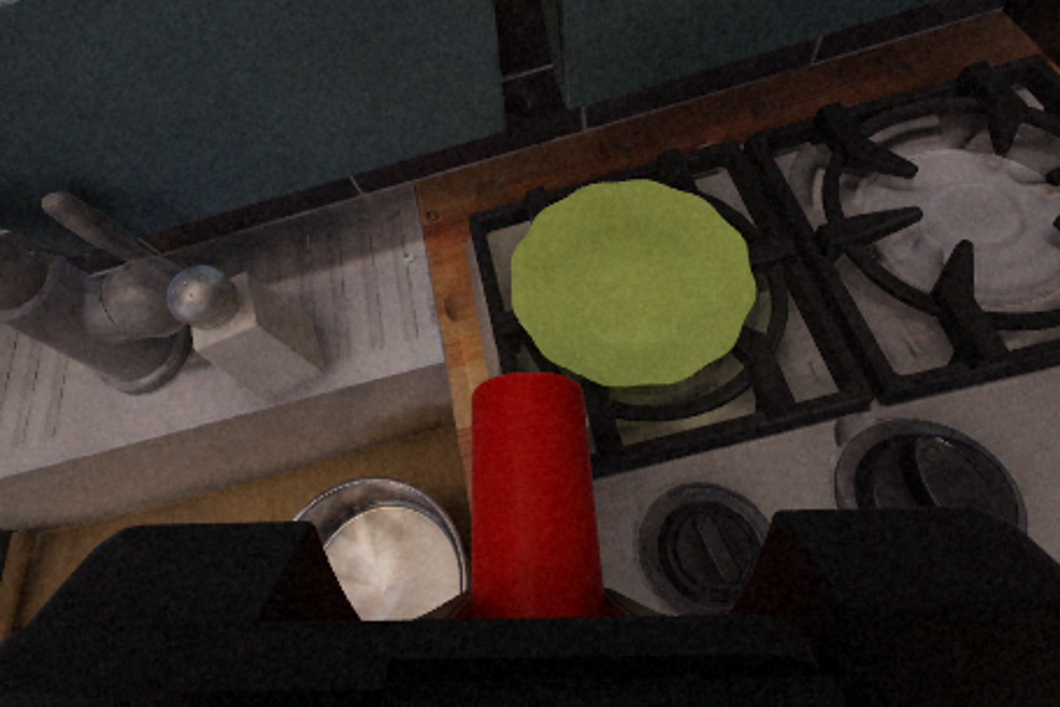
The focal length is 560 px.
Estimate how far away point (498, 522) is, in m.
0.142
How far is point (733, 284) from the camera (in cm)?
22.4
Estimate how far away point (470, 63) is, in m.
0.220
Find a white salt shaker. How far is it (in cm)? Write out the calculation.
Pixel: (249, 333)
Edge pixels: (176, 276), (312, 378)
Apparent span = √((312 − 176)² + (378 − 276)²) = 170 px
Actual span ≈ 7.8 cm
Distance = focal length × actual span ÷ apparent span = 560 × 7.8 ÷ 170 = 25.7 cm
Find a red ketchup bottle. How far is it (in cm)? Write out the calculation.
Pixel: (517, 461)
Edge pixels: (472, 495), (594, 495)
Apparent span = 594 − 472 = 122 px
Actual span ≈ 3.3 cm
Distance = focal length × actual span ÷ apparent span = 560 × 3.3 ÷ 122 = 15.1 cm
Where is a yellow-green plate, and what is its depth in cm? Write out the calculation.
Pixel: (640, 247)
Edge pixels: (511, 283), (755, 283)
Apparent span = 755 − 511 = 244 px
Actual span ≈ 9.7 cm
Distance = focal length × actual span ÷ apparent span = 560 × 9.7 ÷ 244 = 22.3 cm
